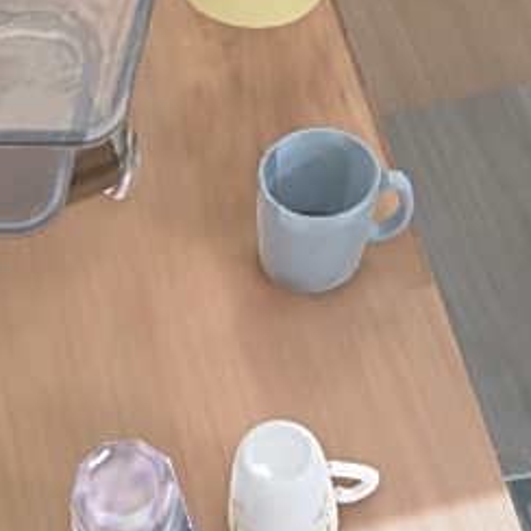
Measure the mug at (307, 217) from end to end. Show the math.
True size ≈ 11.6 cm
Endpoints: (262, 263), (372, 152)
Apparent size = √((372 - 262)² + (263 - 152)²) = 156 px
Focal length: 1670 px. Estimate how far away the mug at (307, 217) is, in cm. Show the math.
Depth = focal length · true size / apparent size = 1670 · 11.6 / 156 = 124.2 cm
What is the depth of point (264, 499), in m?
1.034
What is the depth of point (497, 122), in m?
2.519
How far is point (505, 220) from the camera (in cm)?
240.1
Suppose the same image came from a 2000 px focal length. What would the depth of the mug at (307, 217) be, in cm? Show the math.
Depth = focal length · true size / apparent size = 2000 · 11.6 / 156 = 148.7 cm
